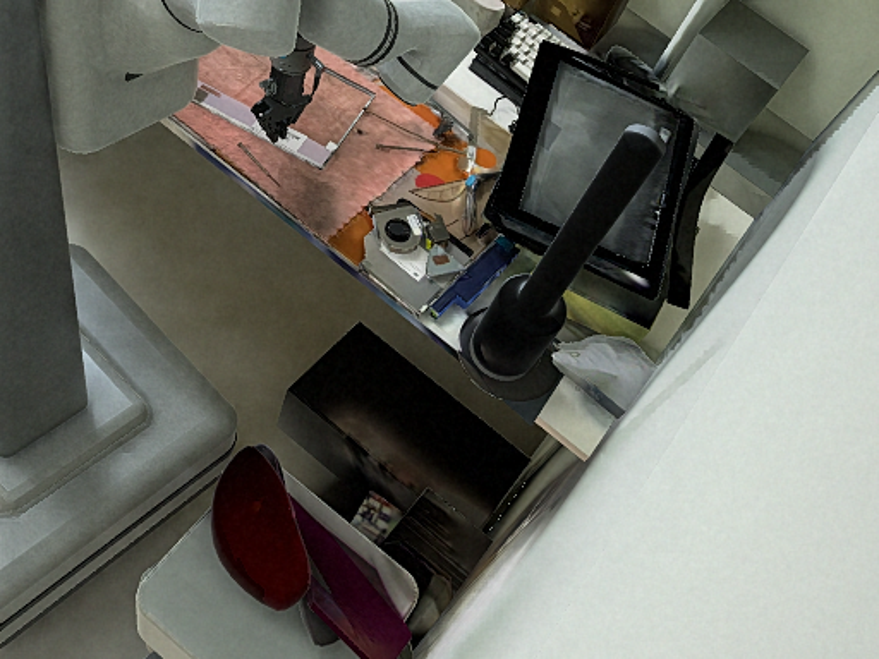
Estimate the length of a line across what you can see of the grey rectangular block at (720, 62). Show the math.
Physical size: about 15.9 cm
Edge pixels: (692, 41), (770, 100)
Apparent size = sqrt((770 - 692)^2 + (100 - 41)^2) = 98 px
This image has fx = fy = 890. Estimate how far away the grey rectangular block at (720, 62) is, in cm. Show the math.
Distance from the camera = focal length * physical size / apparent size = 890 * 15.9 / 98 = 144.4 cm
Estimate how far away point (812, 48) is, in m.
1.50
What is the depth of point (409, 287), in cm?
124.8
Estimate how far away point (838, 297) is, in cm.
59.8
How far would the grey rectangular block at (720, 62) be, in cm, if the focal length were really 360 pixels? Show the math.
Distance from the camera = focal length * physical size / apparent size = 360 * 15.9 / 98 = 58.4 cm
